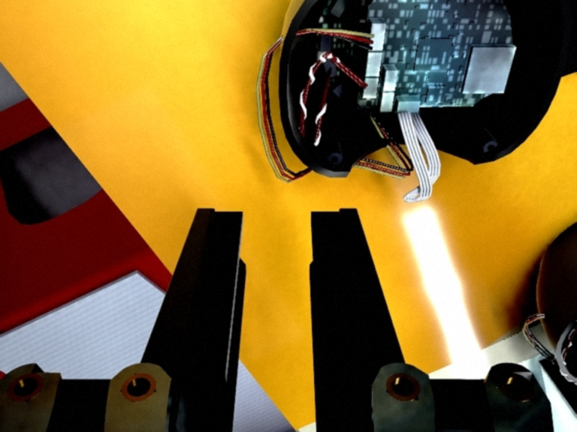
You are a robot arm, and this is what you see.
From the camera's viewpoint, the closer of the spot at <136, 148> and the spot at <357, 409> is the spot at <357, 409>.
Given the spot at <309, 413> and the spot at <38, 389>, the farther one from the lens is the spot at <309, 413>.
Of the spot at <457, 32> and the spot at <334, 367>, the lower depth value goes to the spot at <334, 367>.
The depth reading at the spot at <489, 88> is one hundred ninety-five millimetres.
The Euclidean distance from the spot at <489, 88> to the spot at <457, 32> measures twenty-three millimetres.
